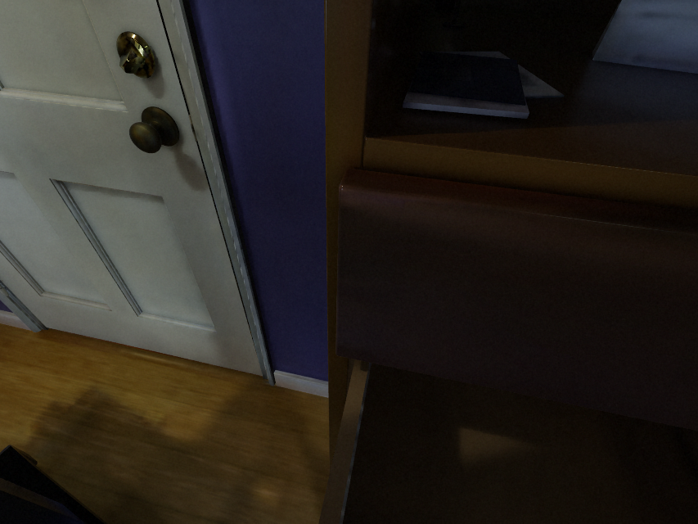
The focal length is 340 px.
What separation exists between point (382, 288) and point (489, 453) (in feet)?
0.86

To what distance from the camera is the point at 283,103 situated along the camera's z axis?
1.762 ft

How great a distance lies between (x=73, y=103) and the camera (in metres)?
0.62

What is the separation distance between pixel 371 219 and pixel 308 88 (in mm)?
457

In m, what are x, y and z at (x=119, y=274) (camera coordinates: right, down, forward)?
(-0.676, 0.037, 0.991)

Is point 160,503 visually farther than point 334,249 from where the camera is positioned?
Yes

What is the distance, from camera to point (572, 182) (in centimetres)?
12.7

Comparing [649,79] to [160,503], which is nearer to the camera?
[649,79]

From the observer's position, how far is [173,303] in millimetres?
1038

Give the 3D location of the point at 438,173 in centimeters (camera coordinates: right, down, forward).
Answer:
(3.5, -3.5, 13.5)

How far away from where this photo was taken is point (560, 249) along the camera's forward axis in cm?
12.7

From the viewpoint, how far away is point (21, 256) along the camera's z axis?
1036 mm

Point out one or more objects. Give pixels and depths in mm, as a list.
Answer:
- cabinet top drawer [682,325]: 140 mm
- dark booklet [479,74]: 180 mm

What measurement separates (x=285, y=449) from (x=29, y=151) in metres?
1.01

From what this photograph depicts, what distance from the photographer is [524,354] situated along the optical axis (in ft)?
0.57

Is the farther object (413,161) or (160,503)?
(160,503)

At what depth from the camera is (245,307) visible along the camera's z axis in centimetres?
94.3

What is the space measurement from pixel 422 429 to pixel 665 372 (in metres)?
0.22
